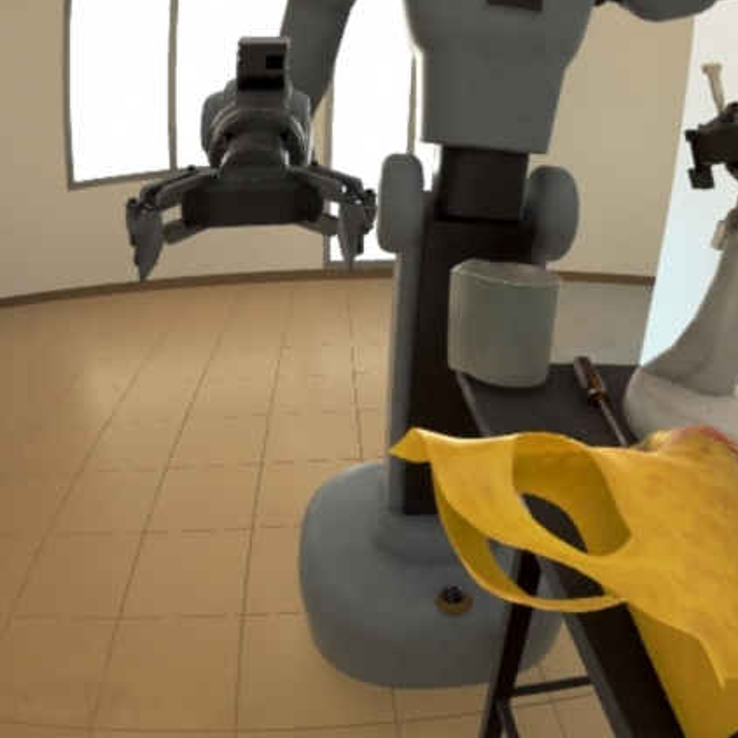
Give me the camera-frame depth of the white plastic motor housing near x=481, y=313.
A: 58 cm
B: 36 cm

A

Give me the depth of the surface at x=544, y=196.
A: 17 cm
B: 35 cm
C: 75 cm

C

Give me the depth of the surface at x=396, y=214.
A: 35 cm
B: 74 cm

B

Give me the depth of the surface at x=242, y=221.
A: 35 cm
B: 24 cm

A

